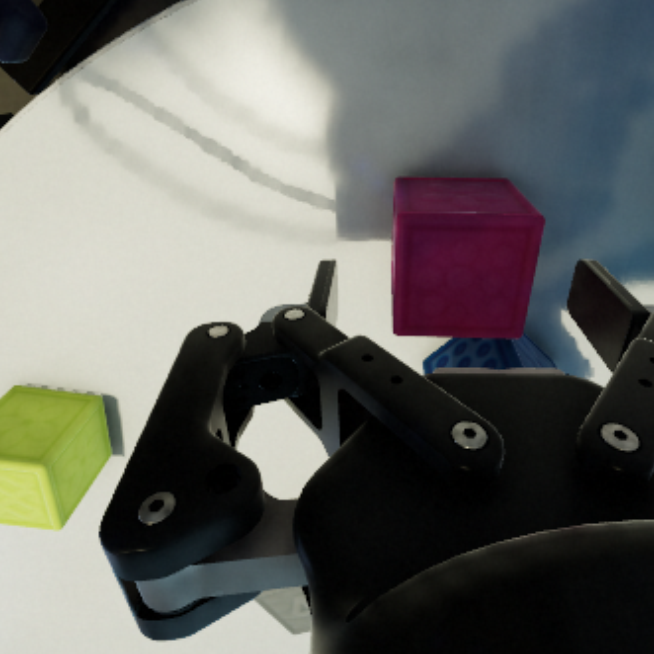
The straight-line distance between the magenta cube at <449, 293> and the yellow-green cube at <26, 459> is 23.4 centimetres.
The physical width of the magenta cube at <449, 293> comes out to 5.4 centimetres.
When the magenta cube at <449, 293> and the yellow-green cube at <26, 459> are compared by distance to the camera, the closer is the magenta cube.
